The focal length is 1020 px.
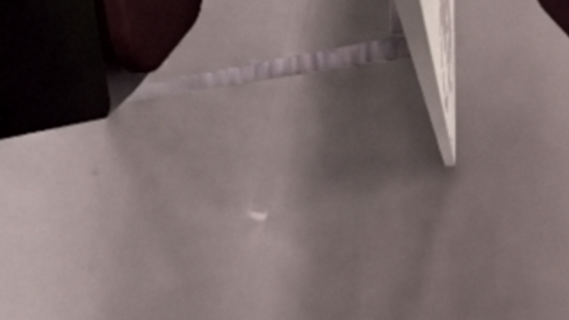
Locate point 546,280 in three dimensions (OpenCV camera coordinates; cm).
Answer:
(11.1, 5.1, 42.7)

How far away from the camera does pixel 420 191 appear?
0.42 metres

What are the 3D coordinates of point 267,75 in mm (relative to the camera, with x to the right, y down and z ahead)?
(-4, -22, 273)

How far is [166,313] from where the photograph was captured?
15.57 inches

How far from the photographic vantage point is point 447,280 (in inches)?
16.47

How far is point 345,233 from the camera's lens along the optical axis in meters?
0.41

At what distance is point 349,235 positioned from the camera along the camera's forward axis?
41.2 centimetres

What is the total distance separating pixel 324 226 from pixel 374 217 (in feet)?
0.07

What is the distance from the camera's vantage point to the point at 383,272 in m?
0.41

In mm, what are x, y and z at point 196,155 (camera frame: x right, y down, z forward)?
(-33, -2, 403)

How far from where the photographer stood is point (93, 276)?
392 millimetres

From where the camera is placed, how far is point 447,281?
0.42m

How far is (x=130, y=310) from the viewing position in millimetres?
393

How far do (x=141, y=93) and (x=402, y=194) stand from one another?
123 millimetres
